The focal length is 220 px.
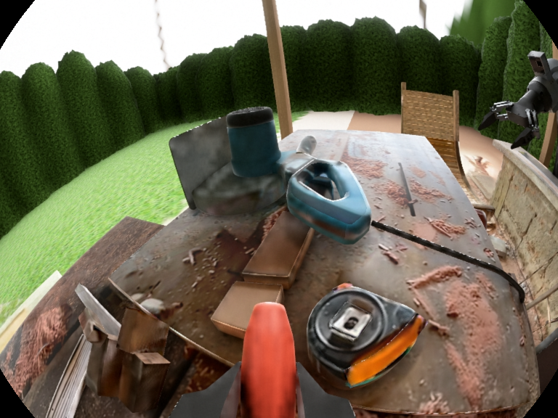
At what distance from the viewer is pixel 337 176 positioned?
0.315 meters

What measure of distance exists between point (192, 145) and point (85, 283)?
0.318 metres

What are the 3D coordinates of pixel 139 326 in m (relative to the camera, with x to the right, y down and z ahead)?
(-0.122, 0.103, 0.148)

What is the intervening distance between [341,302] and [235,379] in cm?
12.0

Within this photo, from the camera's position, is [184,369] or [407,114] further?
[407,114]

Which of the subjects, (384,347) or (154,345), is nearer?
(384,347)

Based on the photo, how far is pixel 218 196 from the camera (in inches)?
13.31

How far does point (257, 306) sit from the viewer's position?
88 mm

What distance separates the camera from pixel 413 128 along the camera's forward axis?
1.412m

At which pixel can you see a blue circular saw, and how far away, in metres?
(206, 167), 0.396 metres

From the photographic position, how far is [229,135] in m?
0.359

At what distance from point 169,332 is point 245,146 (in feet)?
0.965

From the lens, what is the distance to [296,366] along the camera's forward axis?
0.072 meters

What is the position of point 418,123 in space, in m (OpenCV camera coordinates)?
(1.078, -0.661, 1.394)

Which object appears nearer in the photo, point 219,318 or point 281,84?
point 219,318

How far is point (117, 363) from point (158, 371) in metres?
0.040

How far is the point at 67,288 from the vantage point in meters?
0.256

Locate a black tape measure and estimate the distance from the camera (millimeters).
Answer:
(378, 329), 134 millimeters

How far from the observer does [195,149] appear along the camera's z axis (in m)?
0.362

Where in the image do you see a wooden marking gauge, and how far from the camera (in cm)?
(121, 353), 13.3 cm
